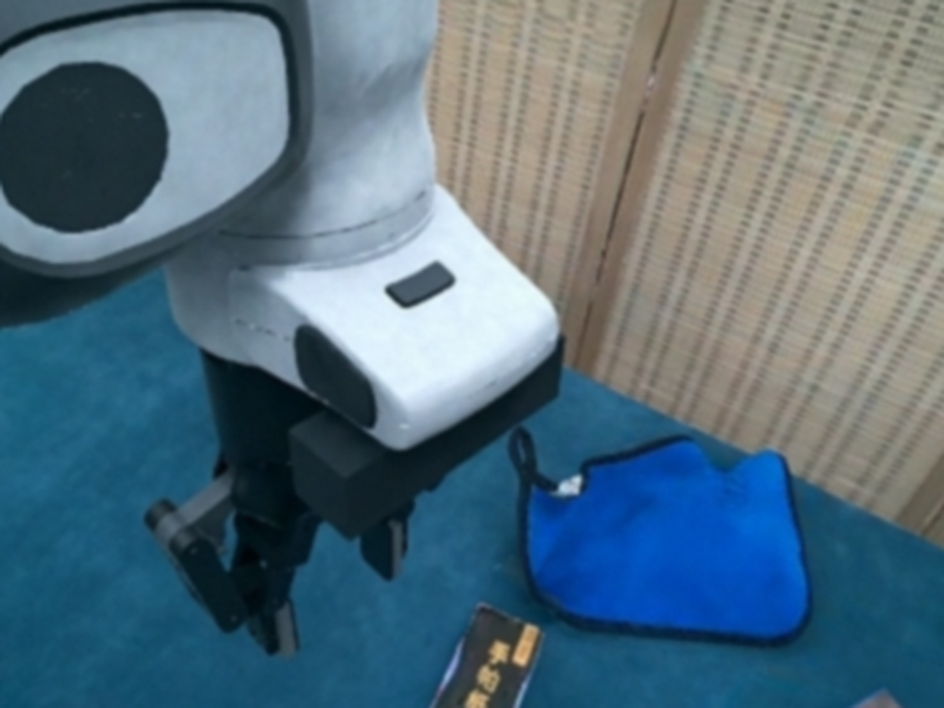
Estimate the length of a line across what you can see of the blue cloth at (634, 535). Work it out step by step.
True size: about 22.3 cm
Endpoints: (519, 529), (804, 546)
Apparent size = sqrt((804 - 519)^2 + (546 - 529)^2) = 286 px
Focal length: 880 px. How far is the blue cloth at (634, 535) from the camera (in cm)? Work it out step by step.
Distance = focal length * true size / apparent size = 880 * 22.3 / 286 = 68.6 cm
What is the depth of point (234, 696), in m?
0.578
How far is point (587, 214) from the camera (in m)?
1.134
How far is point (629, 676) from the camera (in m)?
0.612
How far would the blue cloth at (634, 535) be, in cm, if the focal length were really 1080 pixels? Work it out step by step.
Distance = focal length * true size / apparent size = 1080 * 22.3 / 286 = 84.2 cm
